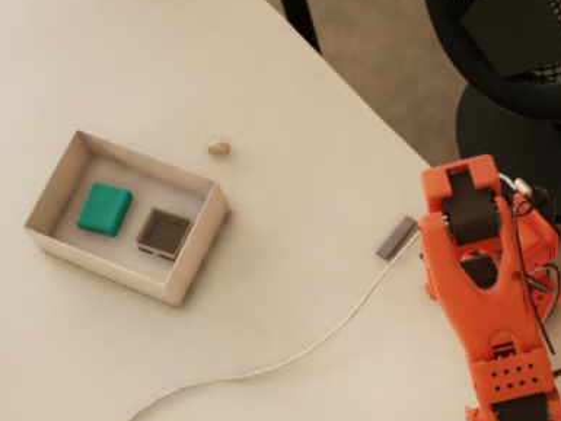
distance camera to the surface at (212,70): 121 cm
distance camera to the surface at (232,280): 110 cm
distance camera to the open rectangular bin at (76,184): 117 cm
distance camera to the surface at (38,265): 114 cm
distance camera to the surface at (471,24): 152 cm
